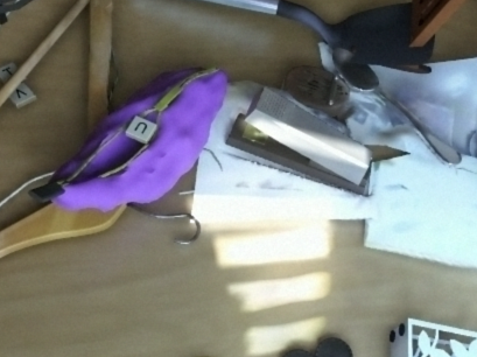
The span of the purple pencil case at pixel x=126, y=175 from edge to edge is eight centimetres.
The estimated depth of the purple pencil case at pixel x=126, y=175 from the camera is forty-two centimetres.
